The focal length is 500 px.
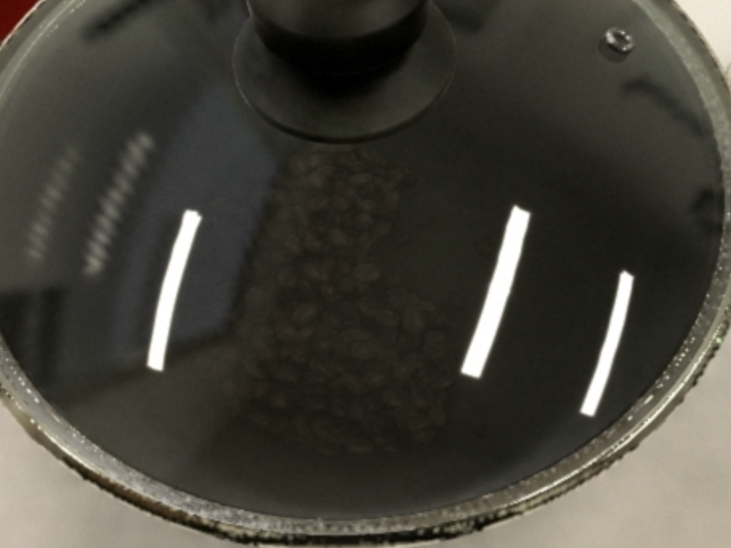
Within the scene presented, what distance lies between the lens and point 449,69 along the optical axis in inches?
5.17

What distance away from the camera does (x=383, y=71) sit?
0.12 metres

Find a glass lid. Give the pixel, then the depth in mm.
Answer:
(313,253), 118 mm

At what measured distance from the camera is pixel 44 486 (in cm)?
22.2

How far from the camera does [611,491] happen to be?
21.1 centimetres

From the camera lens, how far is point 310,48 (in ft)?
0.36

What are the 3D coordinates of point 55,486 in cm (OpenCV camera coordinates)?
(-13.6, 9.4, 22.1)

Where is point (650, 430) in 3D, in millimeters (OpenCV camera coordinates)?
(68, 37, 115)

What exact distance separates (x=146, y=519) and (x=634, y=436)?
19.8 centimetres

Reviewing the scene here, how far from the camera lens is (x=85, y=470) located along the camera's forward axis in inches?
4.54

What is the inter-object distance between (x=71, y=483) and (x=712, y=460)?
28.5 centimetres

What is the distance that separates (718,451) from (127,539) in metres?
0.26

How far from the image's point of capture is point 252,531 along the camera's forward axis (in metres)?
0.11

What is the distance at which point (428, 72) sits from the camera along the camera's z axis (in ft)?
0.42

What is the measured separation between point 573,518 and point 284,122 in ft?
0.65
